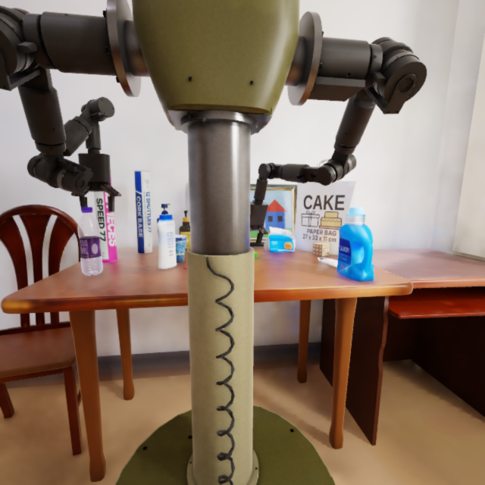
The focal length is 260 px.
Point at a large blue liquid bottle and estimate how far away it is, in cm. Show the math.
Pixel: (352, 258)
Edge pixels: (355, 214), (355, 281)
Span in pixels = 281 - 214 = 67 px
Physical span ≈ 21.9 cm
Depth = focal length * physical span / span in pixels = 260 * 21.9 / 67 = 85.0 cm
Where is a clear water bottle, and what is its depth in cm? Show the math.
Pixel: (92, 262)
Edge pixels: (86, 210), (93, 274)
Span in pixels = sqrt((93 - 86)^2 + (274 - 210)^2) = 64 px
Physical span ≈ 21.6 cm
Depth = focal length * physical span / span in pixels = 260 * 21.6 / 64 = 87.8 cm
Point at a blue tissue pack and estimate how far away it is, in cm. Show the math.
Pixel: (273, 242)
Edge pixels: (264, 243), (295, 243)
Span in pixels = 295 - 264 = 31 px
Physical span ≈ 15.6 cm
Depth = focal length * physical span / span in pixels = 260 * 15.6 / 31 = 130.8 cm
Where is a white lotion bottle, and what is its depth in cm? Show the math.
Pixel: (164, 257)
Edge pixels: (166, 214), (167, 268)
Span in pixels = sqrt((167 - 166)^2 + (268 - 214)^2) = 54 px
Physical span ≈ 20.3 cm
Depth = focal length * physical span / span in pixels = 260 * 20.3 / 54 = 97.7 cm
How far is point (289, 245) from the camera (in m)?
1.304
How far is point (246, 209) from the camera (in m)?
0.560
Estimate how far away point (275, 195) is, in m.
1.486
